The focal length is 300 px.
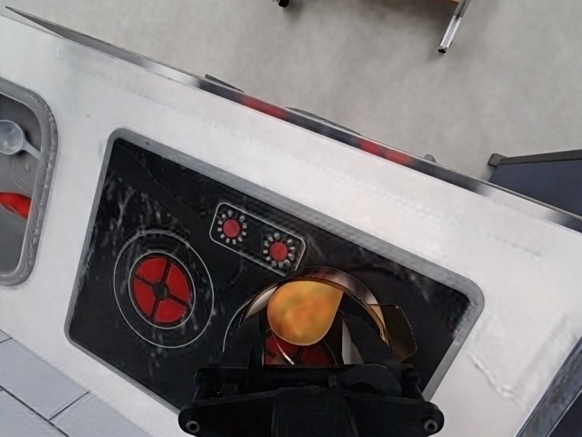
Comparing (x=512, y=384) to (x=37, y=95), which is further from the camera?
(x=37, y=95)

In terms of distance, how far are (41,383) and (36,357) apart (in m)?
0.03

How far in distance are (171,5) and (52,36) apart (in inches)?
35.19

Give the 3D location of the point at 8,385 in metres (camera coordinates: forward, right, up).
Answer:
(0.253, -0.235, -0.139)

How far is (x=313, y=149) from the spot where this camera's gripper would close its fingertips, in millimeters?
112

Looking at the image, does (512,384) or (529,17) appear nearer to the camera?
(512,384)

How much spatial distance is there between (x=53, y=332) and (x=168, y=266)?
150mm

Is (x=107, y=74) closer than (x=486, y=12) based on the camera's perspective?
Yes

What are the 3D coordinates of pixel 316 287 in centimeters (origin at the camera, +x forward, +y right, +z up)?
(17.2, 1.5, -3.9)

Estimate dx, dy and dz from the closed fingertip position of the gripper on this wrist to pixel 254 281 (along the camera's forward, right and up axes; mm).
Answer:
(27, -32, 25)

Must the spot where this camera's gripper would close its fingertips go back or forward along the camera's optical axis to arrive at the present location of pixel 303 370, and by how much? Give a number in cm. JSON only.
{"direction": "back", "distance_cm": 4.3}

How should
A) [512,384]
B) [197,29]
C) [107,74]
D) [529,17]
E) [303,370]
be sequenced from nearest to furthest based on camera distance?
[303,370] < [512,384] < [107,74] < [529,17] < [197,29]

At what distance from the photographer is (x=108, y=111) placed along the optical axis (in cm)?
23.2

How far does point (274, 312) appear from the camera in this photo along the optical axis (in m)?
0.18

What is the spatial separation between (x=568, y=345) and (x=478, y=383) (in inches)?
2.01

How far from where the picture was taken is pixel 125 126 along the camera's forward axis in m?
0.23

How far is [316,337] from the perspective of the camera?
0.18m

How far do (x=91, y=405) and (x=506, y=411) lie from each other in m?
0.31

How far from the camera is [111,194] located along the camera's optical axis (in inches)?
9.27

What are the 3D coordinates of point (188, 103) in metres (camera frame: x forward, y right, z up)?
(0.213, -0.071, 0.080)

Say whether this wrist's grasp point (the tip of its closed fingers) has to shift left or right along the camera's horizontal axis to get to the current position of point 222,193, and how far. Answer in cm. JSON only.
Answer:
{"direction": "left", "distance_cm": 5.4}

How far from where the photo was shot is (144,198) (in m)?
0.23

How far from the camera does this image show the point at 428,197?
176mm

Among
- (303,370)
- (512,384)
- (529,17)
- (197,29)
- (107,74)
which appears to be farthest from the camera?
(197,29)

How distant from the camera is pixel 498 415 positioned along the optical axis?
179 millimetres

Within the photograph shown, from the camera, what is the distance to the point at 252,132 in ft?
0.66

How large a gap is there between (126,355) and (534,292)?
0.29 meters
